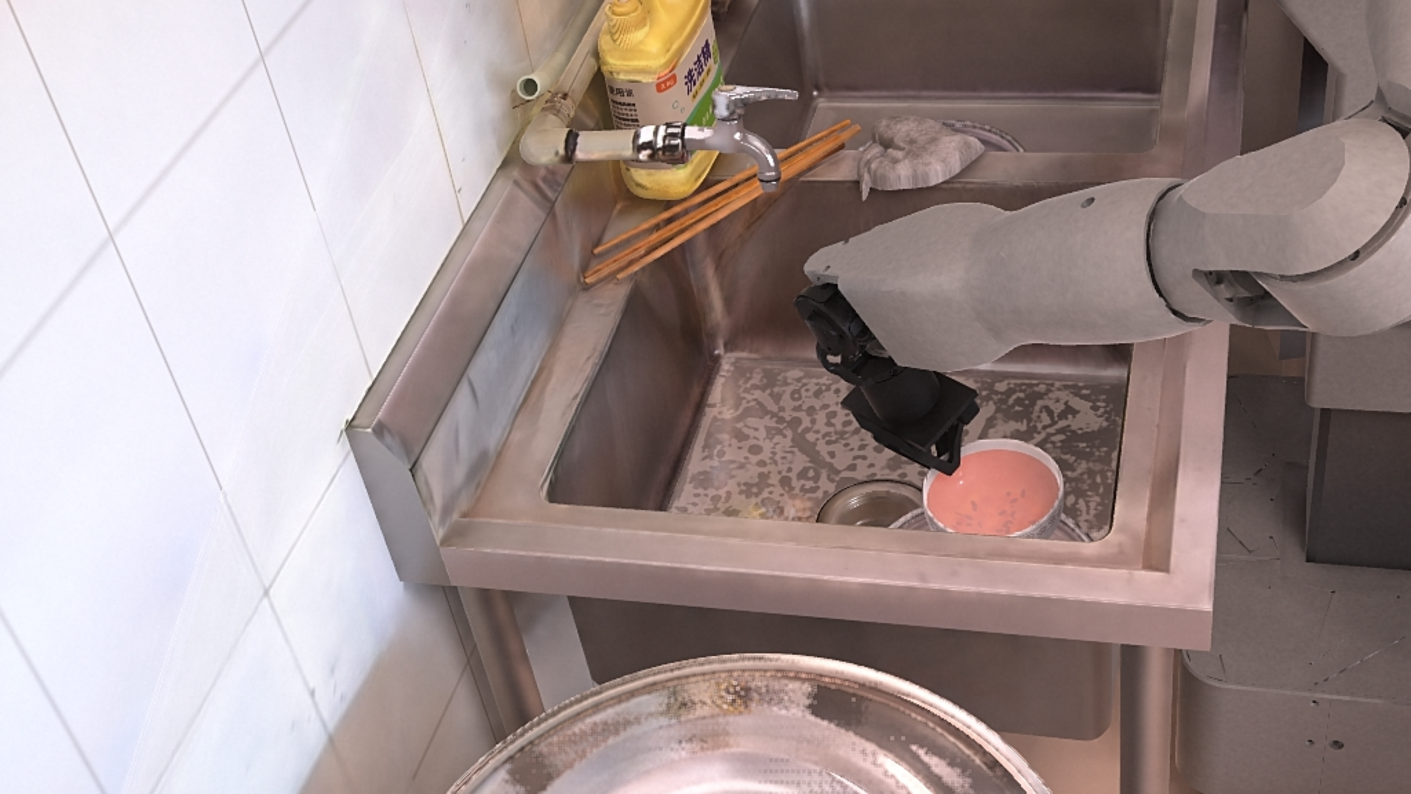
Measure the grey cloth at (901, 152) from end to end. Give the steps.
Actual size: about 11.1 cm
Edges: (858, 162), (974, 136)
Apparent size = sqrt((974 - 858)^2 + (162 - 136)^2) = 119 px
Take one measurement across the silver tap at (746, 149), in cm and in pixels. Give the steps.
Actual size: about 7.4 cm
Edges: (702, 126), (781, 168)
Apparent size = sqrt((781 - 702)^2 + (168 - 126)^2) = 89 px
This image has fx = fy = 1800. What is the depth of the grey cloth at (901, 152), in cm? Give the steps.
Depth = focal length * actual size / apparent size = 1800 * 11.1 / 119 = 167.9 cm
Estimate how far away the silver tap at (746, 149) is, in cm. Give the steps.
Depth = focal length * actual size / apparent size = 1800 * 7.4 / 89 = 149.7 cm
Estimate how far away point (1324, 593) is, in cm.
192.8
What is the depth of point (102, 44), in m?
1.021
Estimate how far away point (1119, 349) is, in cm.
175.6
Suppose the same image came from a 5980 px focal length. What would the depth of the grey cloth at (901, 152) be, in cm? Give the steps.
Depth = focal length * actual size / apparent size = 5980 * 11.1 / 119 = 557.8 cm
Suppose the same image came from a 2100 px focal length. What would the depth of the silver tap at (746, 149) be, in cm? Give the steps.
Depth = focal length * actual size / apparent size = 2100 * 7.4 / 89 = 174.6 cm
